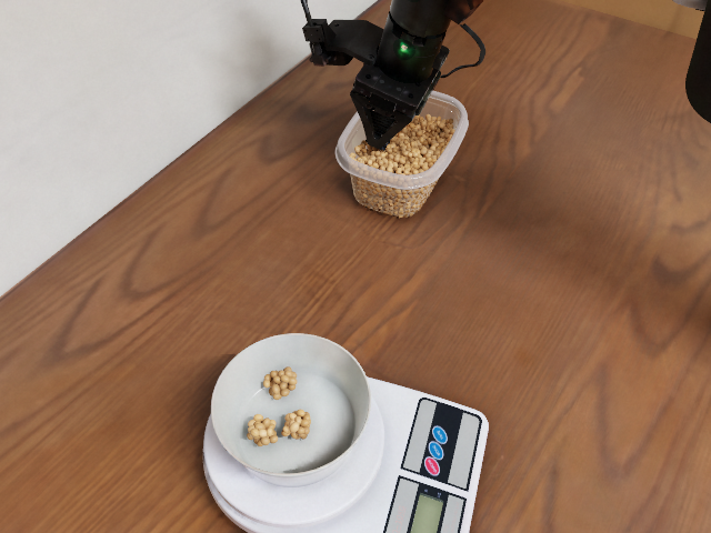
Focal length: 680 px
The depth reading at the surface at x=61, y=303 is 0.671 m.
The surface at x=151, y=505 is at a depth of 0.539 m.
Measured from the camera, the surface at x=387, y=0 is 1.069 m away.
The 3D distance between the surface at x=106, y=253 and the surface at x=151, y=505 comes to 0.288 m.
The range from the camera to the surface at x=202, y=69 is 0.789 m.
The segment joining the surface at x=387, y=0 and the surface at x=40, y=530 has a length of 0.881 m.
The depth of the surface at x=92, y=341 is 0.642 m.
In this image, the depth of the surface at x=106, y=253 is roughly 0.715 m.
